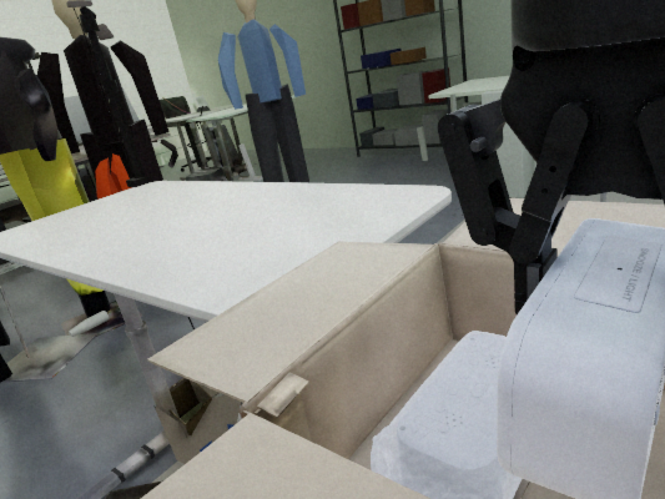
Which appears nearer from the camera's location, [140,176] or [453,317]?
[453,317]

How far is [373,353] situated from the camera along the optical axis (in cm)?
38.7

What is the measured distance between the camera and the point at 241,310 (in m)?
0.41

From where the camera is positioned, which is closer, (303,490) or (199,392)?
(303,490)

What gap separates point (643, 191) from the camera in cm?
16.7

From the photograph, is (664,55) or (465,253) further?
(465,253)

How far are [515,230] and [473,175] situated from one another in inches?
1.15

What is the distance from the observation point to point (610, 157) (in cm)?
16.8

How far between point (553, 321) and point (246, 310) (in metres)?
0.29

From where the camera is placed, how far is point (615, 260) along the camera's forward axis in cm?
19.9

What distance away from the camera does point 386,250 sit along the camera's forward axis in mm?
472

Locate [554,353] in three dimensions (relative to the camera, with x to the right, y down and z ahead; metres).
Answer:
(0.073, 0.034, 0.157)

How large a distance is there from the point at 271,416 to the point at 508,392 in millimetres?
171

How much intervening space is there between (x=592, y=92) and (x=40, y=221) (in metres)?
1.59

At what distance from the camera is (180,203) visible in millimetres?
1315

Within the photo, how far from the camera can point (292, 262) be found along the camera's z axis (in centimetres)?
78.0

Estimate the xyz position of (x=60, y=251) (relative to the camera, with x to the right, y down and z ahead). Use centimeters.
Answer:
(-61.2, 0.5, 109.4)
